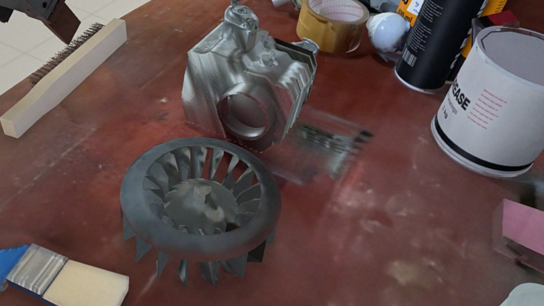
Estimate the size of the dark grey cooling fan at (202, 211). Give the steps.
Physical size ≈ 13.1 cm
Opposite edges: (120, 213), (281, 210)
Apparent size = √((281 - 120)² + (213 - 210)²) = 161 px
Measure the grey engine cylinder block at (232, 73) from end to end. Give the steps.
Physical size ≈ 12.8 cm
Opposite edges: (194, 45), (296, 119)
Apparent size = √((296 - 194)² + (119 - 45)²) = 126 px
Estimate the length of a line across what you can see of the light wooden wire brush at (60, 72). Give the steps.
Physical size ≈ 4.0 cm
Opposite edges: (50, 61), (74, 88)
Apparent size = √((74 - 50)² + (88 - 61)²) = 36 px
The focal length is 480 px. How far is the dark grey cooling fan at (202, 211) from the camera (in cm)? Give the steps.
Distance from the camera = focal length × physical size / apparent size = 480 × 13.1 / 161 = 39.1 cm
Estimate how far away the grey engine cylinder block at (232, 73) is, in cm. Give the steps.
Distance from the camera = focal length × physical size / apparent size = 480 × 12.8 / 126 = 48.8 cm
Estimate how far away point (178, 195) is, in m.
0.424
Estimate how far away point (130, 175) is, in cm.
41.2
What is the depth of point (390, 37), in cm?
65.2
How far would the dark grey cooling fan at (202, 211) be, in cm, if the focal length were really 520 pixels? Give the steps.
Distance from the camera = focal length × physical size / apparent size = 520 × 13.1 / 161 = 42.3 cm
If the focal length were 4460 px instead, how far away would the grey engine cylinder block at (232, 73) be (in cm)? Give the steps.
Distance from the camera = focal length × physical size / apparent size = 4460 × 12.8 / 126 = 453.1 cm
